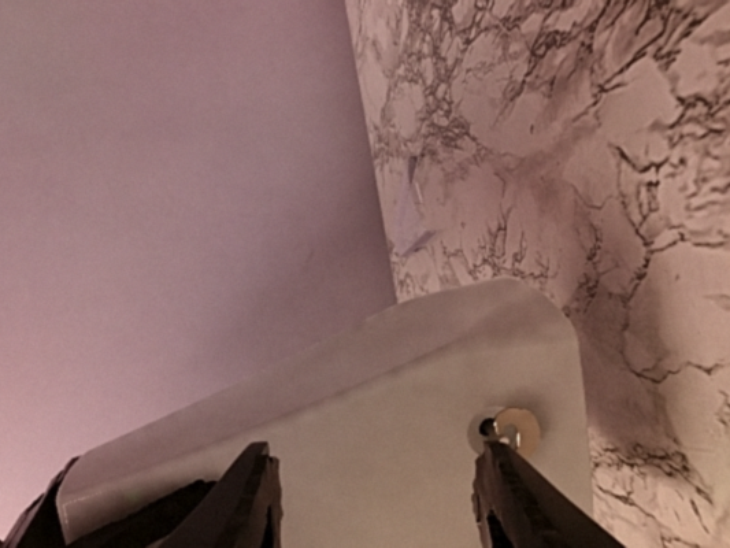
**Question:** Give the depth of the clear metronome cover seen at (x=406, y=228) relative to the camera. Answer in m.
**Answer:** 0.553 m

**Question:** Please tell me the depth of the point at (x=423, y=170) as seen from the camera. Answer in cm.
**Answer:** 52.1 cm

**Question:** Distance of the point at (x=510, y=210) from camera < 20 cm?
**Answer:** No

